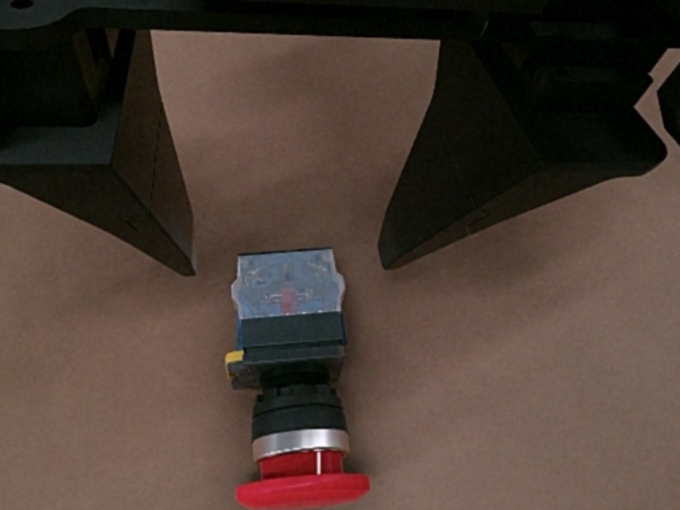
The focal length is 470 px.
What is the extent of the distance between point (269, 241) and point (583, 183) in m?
0.124

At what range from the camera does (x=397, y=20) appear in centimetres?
7.5

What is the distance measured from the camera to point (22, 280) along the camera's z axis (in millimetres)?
177

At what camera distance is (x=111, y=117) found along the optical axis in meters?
0.078

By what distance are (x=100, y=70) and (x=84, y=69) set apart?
0.010m

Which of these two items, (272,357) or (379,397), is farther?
(379,397)

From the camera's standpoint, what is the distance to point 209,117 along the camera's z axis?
0.223 metres

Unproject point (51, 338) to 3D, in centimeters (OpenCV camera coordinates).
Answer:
(-10.9, 3.1, 16.8)

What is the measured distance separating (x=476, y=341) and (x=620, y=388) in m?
0.052

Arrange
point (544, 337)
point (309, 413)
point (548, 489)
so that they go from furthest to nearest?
point (544, 337) → point (548, 489) → point (309, 413)

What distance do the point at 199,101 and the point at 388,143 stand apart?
3.74 inches

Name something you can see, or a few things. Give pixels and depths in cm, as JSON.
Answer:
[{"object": "red button", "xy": [299, 408], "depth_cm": 13.4}]

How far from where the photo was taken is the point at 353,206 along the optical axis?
0.679ft

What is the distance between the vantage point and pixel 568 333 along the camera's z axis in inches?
7.44

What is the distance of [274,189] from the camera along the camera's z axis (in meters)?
0.208

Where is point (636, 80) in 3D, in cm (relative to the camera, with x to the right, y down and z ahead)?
(5.7, -3.4, 9.8)

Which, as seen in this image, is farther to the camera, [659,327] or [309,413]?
[659,327]

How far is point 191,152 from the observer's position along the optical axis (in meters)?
0.213
